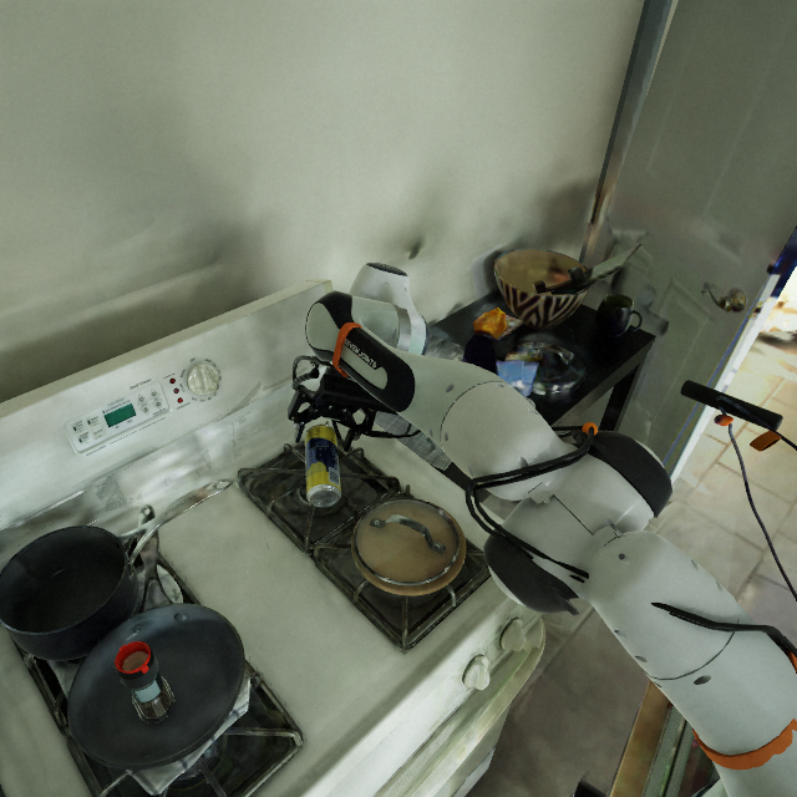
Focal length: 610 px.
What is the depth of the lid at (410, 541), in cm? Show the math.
True size ≈ 16.5 cm
Edges: (353, 541), (459, 541)
Size in pixels = 459 - 353 = 106 px
Depth = focal length · true size / size in pixels = 610 · 16.5 / 106 = 95.0 cm
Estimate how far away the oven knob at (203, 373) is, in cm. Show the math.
True size ≈ 5.3 cm
Edges: (203, 362), (203, 395)
Size in pixels = 395 - 362 = 33 px
Depth = focal length · true size / size in pixels = 610 · 5.3 / 33 = 98.0 cm
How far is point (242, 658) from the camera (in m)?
0.77
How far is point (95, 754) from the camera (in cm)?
69.0
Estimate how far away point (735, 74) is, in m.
1.63
